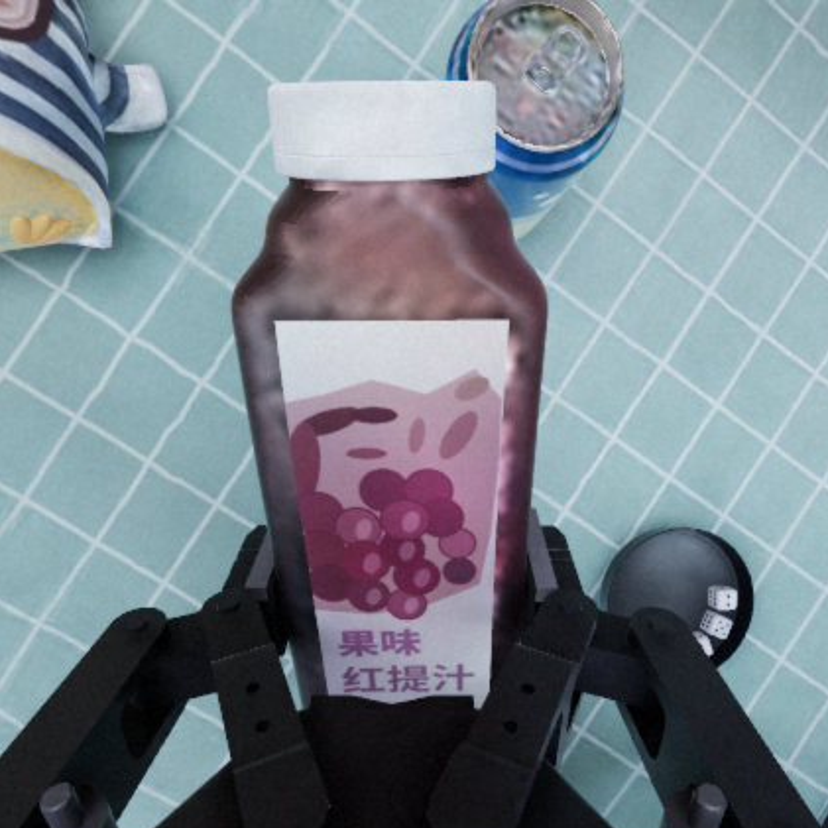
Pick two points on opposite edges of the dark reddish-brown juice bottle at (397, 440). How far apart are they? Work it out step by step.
Real size ≈ 5.8 cm
Endpoints: (252, 443), (536, 439)
Apparent size = √((536 - 252)² + (443 - 439)²) = 284 px
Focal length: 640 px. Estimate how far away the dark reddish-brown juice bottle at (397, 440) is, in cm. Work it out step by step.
Depth = focal length × real size / apparent size = 640 × 5.8 / 284 = 13.1 cm
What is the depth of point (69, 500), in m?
0.31
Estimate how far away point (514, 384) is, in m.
0.12
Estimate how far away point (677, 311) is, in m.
0.34
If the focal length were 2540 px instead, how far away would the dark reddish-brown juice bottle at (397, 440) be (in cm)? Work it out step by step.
Depth = focal length × real size / apparent size = 2540 × 5.8 / 284 = 51.9 cm
